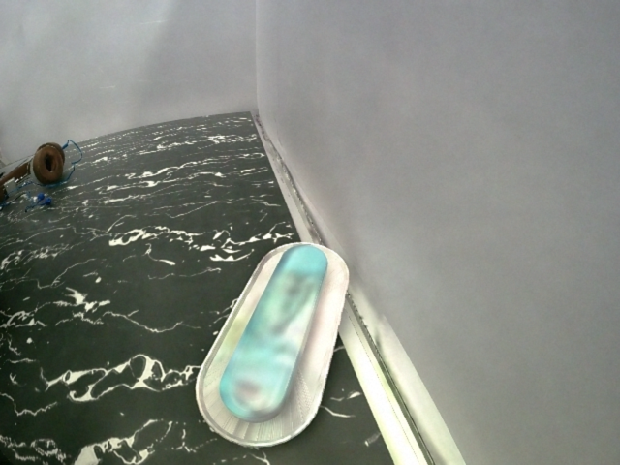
Could you tell me how far apart pixel (90, 161) and the brown headphones at (52, 157) really are? No need to be exact.
9 cm.
closest to cam between the brown headphones at (52, 157) and pixel (205, 253)?
Pixel (205, 253).
Say the depth of pixel (68, 214). No need to be exact.
27 cm.
How far is pixel (325, 327) from where the picture was taken? No need to be exact.
17 cm.
Looking at this photo, is pixel (189, 205) or pixel (170, 443) farther from where the picture was taken?
Pixel (189, 205).
From the camera, how far is pixel (90, 161)? No need to be exact.
44 cm.
